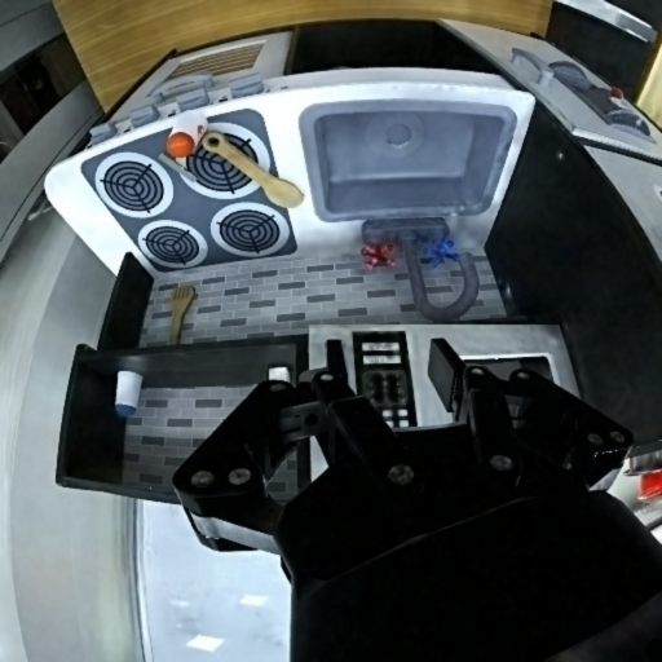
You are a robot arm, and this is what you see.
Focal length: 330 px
the sink basin at <436, 142> camera depth ... 402 millimeters
the white salt shaker at <177, 144> camera depth ... 263 millimeters
the faucet at <460, 307> camera depth ... 357 millimeters
the wooden utensil at <276, 186> camera depth ... 383 millimeters
the fridge door at <596, 110> camera depth ... 253 millimeters
the surface at <215, 468> camera depth ... 76 millimeters
